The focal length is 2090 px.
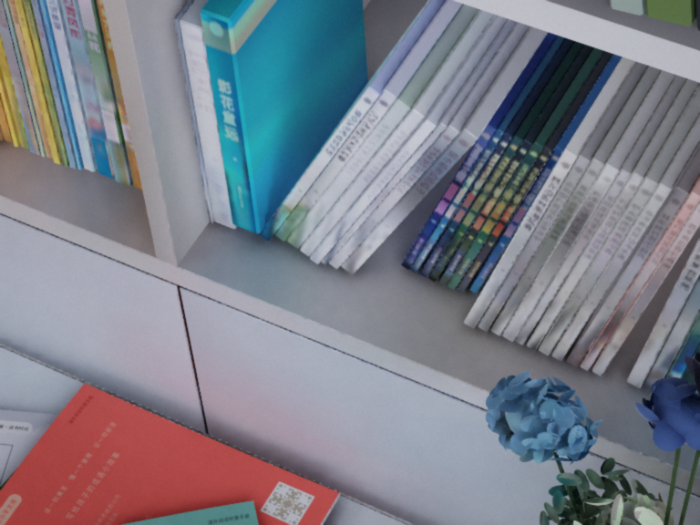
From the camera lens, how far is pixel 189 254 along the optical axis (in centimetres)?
148.5

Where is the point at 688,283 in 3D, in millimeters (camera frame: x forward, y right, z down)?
(1279, 208, 13)

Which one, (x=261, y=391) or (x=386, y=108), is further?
(x=261, y=391)

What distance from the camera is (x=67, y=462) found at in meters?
1.593

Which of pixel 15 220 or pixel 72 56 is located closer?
pixel 72 56

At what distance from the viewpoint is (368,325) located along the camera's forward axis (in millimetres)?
1437

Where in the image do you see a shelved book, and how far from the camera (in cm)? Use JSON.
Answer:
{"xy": [367, 94], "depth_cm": 129.8}

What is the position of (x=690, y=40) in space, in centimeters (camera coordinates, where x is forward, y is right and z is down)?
(106.2, 17.3, -11.3)

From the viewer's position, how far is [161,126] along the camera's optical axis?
1378mm

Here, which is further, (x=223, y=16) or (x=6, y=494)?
(x=6, y=494)

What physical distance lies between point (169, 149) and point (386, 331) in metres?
0.193

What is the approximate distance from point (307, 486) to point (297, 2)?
38.8 cm

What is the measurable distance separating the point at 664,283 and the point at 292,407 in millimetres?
297

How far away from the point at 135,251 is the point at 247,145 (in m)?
0.142

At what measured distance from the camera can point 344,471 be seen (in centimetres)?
158.2

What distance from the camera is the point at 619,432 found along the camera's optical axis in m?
1.370

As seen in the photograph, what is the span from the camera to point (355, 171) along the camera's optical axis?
1.374 m

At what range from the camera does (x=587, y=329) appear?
136.5 centimetres
